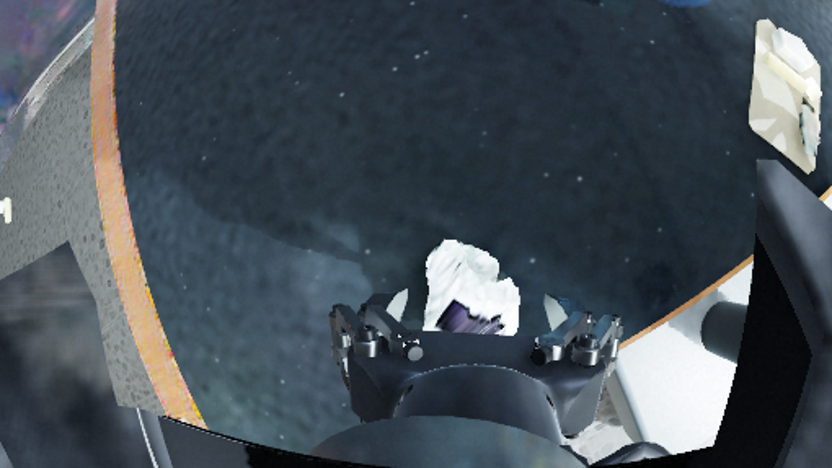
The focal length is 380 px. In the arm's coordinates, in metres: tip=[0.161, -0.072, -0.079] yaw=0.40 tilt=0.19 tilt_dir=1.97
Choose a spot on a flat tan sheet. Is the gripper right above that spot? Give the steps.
Flat tan sheet: pixel (775, 108)
Where the gripper would land: (475, 290)
Error right in the picture ≈ 0.281 m
Error up in the picture ≈ 0.168 m
Picture right, in the arm's axes = (cos(yaw), sin(yaw)) = (cos(0.40), sin(0.40)) = (0.921, 0.389)
Picture up, in the arm's axes = (-sin(yaw), cos(yaw)) = (-0.389, 0.921)
Move = error right × picture right + error up × picture up = 0.281 × (0.921, 0.389) + 0.168 × (-0.389, 0.921) = (0.193, 0.264) m
Target = tip + move = (0.161, -0.072) + (0.193, 0.264) = (0.354, 0.192) m
Distance to move = √(0.193² + 0.264²) = 0.327 m
Lined up (within 0.02 m)? 0.327 ≥ 0.02, so no
